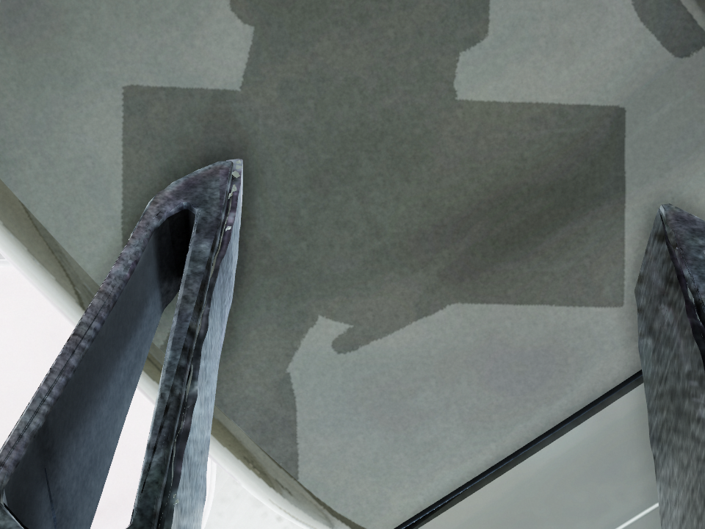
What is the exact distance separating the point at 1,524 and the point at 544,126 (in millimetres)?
84

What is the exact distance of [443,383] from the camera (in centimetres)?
14.8

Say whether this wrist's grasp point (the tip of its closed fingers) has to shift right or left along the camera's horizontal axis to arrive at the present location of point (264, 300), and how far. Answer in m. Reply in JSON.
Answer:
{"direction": "left", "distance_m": 0.020}

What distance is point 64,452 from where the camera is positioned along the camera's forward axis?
9.1 cm

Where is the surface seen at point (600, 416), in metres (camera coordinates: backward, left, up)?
(-0.148, -0.033, -0.020)

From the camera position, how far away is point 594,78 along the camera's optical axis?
0.441ft

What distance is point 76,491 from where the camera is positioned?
9.5 cm

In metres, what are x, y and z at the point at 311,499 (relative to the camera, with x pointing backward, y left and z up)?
(-0.155, 0.006, -0.033)

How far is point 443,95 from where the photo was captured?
13.5 centimetres

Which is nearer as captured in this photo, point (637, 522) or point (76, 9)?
point (76, 9)

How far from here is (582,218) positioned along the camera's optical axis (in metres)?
0.14

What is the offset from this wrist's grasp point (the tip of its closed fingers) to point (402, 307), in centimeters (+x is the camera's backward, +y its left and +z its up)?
(-2.2, 0.2, -1.0)

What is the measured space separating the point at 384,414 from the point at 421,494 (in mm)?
14

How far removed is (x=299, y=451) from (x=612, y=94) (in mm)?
63

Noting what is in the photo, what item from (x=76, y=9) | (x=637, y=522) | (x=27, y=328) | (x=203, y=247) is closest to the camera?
(x=203, y=247)

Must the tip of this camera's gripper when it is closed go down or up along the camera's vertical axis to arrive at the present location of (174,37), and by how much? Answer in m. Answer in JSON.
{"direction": "up", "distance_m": 0.023}

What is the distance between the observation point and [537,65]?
0.13 m

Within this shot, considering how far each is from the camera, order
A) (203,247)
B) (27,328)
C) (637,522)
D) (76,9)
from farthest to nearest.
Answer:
(27,328) → (637,522) → (76,9) → (203,247)

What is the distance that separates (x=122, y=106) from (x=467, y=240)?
0.05 metres

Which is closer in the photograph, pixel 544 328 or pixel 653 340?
pixel 653 340

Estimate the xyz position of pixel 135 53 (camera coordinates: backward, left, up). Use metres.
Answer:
(-0.132, 0.026, 0.025)

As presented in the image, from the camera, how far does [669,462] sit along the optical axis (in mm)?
106

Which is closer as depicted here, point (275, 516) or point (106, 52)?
point (106, 52)

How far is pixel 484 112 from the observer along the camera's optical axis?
13.5cm

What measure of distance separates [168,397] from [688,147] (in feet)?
0.26

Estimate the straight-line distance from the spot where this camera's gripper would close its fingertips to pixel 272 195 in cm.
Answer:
2.5

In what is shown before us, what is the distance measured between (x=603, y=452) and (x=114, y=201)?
0.07 meters
